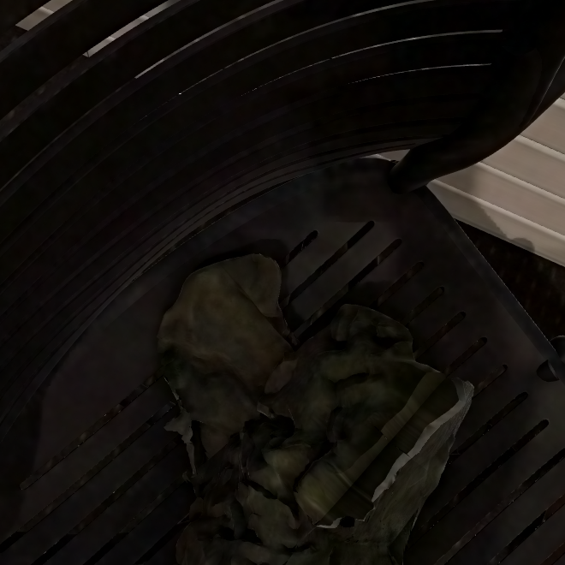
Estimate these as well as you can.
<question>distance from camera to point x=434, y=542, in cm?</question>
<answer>56.0 centimeters.</answer>
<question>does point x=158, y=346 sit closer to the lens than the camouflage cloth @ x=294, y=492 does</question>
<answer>No.</answer>
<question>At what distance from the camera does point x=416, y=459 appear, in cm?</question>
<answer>48.7 centimeters.</answer>
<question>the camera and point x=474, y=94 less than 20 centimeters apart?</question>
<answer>No.</answer>
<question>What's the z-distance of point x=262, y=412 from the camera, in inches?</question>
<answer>20.6 inches.</answer>
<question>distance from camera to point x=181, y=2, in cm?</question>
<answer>28.0 centimeters.</answer>
